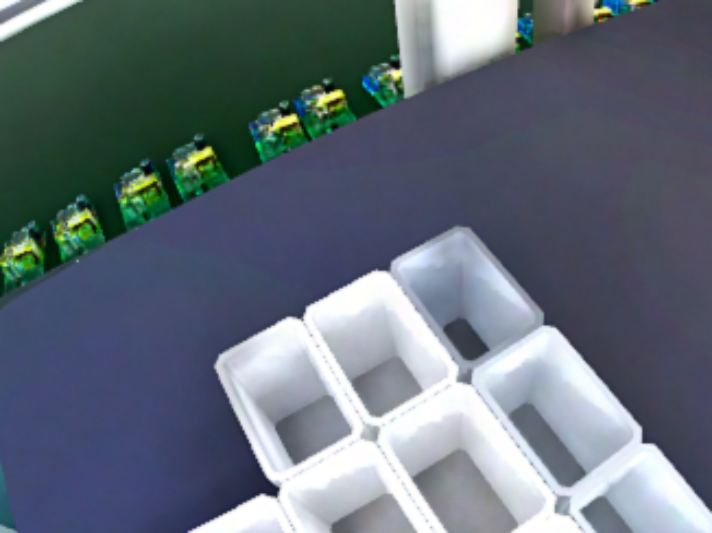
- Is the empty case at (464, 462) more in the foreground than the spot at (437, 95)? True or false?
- True.
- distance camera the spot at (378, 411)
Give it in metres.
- 0.174 m.
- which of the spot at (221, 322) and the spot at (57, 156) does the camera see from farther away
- The spot at (57, 156).
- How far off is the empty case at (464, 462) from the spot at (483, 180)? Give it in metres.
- 0.111 m.
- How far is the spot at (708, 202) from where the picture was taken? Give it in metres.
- 0.200 m.
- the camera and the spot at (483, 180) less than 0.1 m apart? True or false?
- False.
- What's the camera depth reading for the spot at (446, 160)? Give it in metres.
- 0.231 m.
